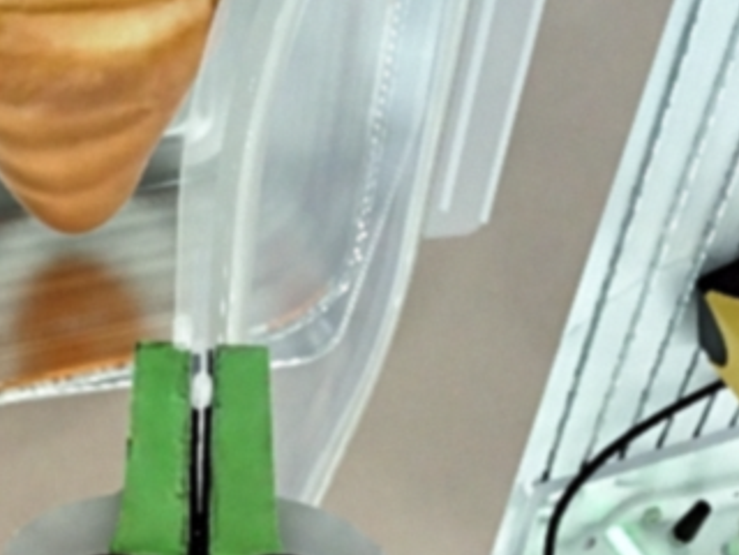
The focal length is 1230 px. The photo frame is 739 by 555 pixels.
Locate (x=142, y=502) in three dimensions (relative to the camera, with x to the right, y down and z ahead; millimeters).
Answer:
(-24, 23, 127)

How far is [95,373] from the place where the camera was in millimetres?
317

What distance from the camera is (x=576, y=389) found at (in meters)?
0.809

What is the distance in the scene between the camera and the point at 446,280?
0.457 m

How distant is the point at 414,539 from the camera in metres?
0.595

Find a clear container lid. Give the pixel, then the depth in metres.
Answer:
[382, 38], 0.205 metres

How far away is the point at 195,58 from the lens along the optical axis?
0.280 metres

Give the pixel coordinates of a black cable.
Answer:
[714,385]

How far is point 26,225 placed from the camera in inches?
13.47

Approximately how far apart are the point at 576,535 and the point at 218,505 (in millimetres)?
842

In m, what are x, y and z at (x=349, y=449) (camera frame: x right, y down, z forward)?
(-0.009, 0.070, 0.516)

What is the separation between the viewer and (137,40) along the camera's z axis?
0.261 m

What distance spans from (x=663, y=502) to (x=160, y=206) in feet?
2.165

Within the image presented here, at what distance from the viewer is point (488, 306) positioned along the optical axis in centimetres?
47.9
